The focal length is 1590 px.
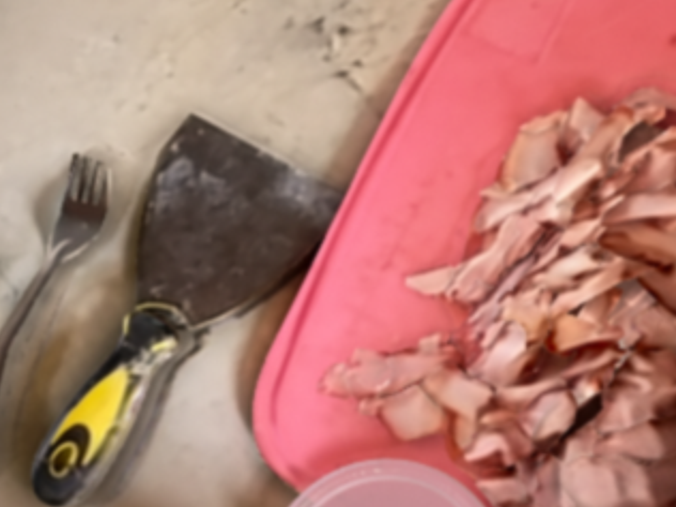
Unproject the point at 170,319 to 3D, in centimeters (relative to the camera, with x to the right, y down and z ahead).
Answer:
(-8.7, 3.4, 82.9)

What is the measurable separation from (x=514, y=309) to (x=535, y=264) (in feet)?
0.089

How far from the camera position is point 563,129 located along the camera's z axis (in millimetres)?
828

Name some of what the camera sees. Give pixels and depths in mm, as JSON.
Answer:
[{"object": "scraper", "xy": [229, 232], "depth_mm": 843}]

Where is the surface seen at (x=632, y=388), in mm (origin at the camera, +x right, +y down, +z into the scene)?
(142, 65, 766)

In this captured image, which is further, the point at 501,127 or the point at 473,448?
the point at 501,127

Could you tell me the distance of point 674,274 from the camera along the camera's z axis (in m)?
0.786

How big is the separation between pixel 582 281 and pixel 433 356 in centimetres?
8.4

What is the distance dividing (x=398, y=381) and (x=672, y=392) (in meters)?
0.135

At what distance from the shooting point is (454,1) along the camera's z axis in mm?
863

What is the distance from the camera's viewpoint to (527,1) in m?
0.858

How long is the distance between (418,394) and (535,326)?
7.0 centimetres

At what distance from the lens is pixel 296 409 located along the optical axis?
2.641 ft

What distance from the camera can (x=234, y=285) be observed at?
832 millimetres

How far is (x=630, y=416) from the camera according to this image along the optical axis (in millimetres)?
761

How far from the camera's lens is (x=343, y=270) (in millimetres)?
825
